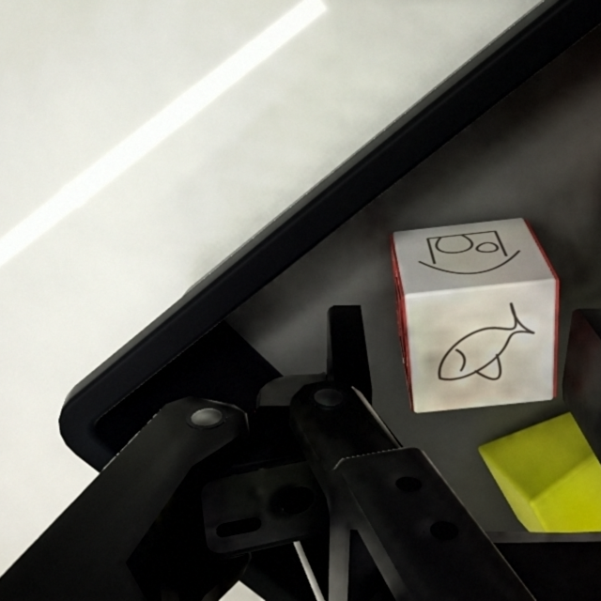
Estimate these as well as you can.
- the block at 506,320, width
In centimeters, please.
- Roughly 3.3 centimeters.
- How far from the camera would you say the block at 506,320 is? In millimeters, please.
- It's roughly 161 millimeters from the lens.
